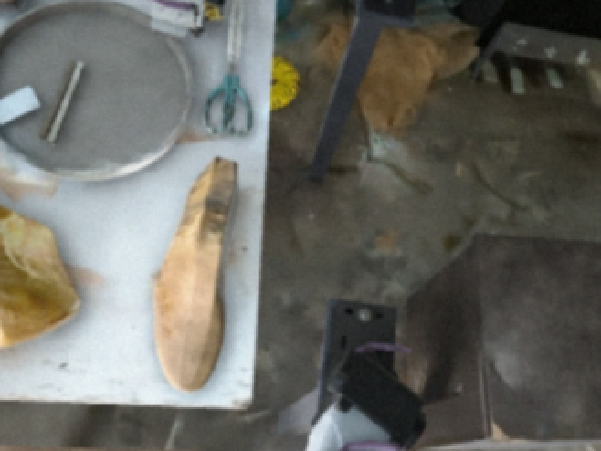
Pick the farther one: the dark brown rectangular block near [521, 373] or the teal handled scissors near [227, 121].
dark brown rectangular block

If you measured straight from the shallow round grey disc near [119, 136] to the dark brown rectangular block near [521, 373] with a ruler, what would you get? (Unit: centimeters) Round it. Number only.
71

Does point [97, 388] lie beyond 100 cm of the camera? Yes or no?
no

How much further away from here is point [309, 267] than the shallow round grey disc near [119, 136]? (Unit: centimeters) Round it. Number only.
68

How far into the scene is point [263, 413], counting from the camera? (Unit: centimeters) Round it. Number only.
122

